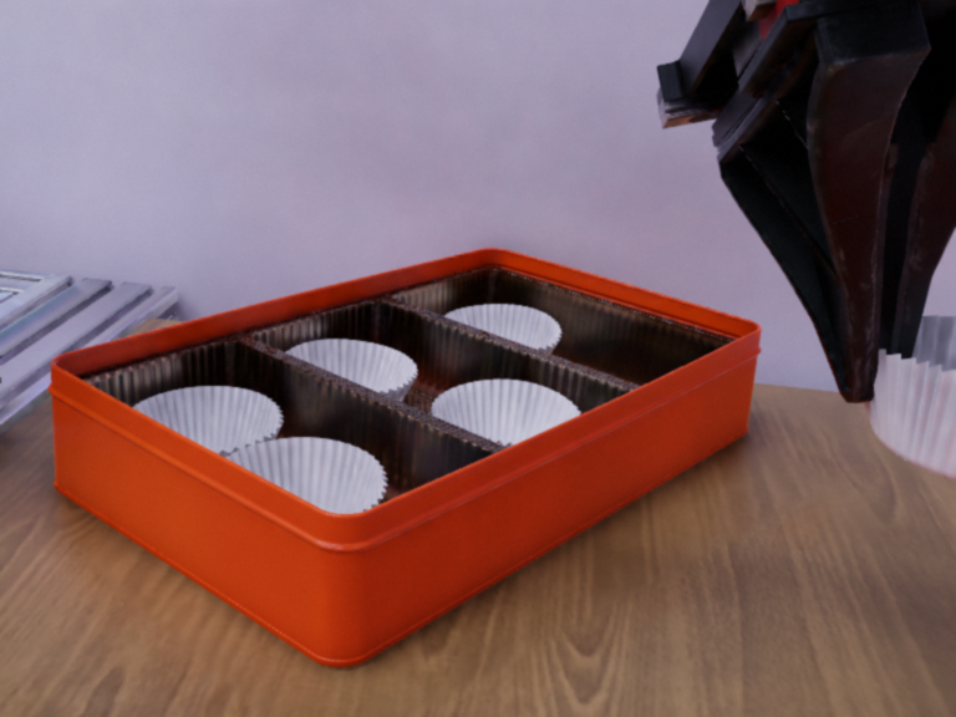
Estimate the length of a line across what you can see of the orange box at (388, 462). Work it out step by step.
True size ≈ 32.9 cm
Edges: (119, 531), (755, 369)
Apparent size = sqrt((755 - 119)^2 + (531 - 369)^2) = 656 px
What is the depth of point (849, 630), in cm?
44.5
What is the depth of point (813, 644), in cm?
43.5
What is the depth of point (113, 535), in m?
0.474
